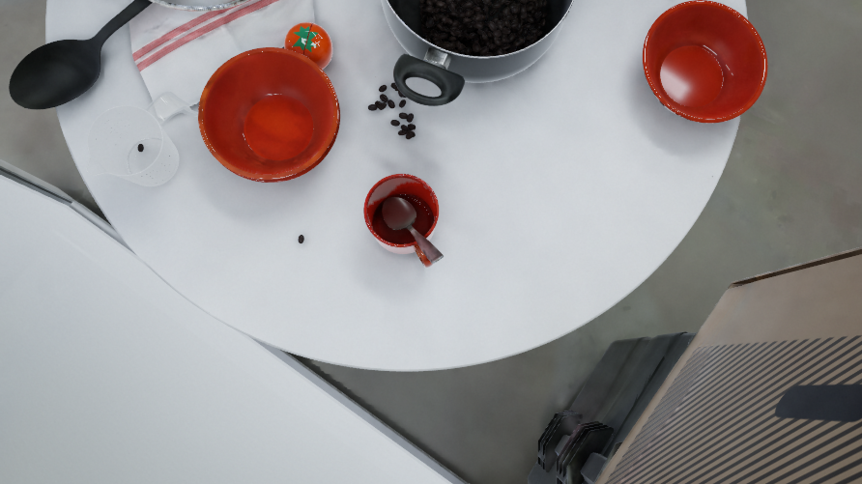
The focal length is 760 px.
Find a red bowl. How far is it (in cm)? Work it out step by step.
Location: (275, 118)
Edge pixels: (198, 113), (339, 113)
Apparent size = 339 - 198 = 141 px
Actual size ≈ 16.3 cm
Depth = focal length * actual size / apparent size = 760 * 16.3 / 141 = 87.9 cm
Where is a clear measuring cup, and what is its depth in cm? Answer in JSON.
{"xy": [117, 139], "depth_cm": 90.6}
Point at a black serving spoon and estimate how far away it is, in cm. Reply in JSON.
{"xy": [38, 76], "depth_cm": 91.4}
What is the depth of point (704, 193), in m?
1.00
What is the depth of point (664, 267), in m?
1.74
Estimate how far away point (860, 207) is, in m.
1.80
